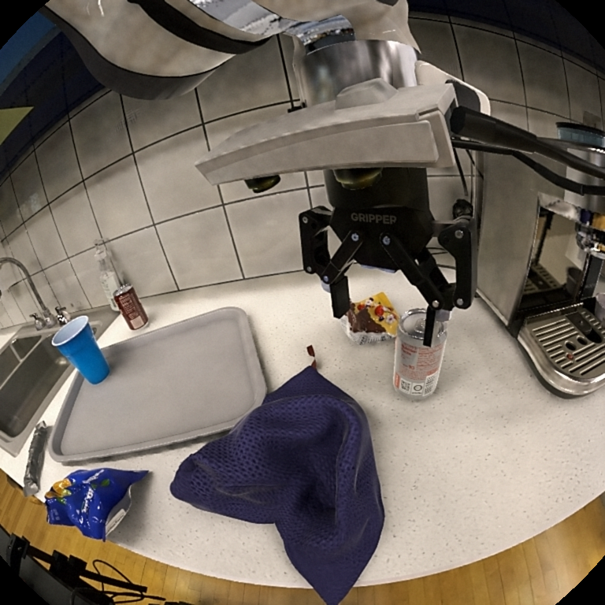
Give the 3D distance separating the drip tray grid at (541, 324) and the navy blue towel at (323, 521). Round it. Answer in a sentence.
A straight line from the drip tray grid at (541, 324) to the navy blue towel at (323, 521) would be 38 cm long.

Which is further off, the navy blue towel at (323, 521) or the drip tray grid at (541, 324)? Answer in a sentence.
Given the navy blue towel at (323, 521) and the drip tray grid at (541, 324), the farther one from the lens is the drip tray grid.

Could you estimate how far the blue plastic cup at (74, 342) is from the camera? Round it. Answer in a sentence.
The scene depth at the blue plastic cup at (74, 342) is 36 cm.

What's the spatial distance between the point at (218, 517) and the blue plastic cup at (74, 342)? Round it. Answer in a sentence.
The distance from the point at (218, 517) to the blue plastic cup at (74, 342) is 38 cm.

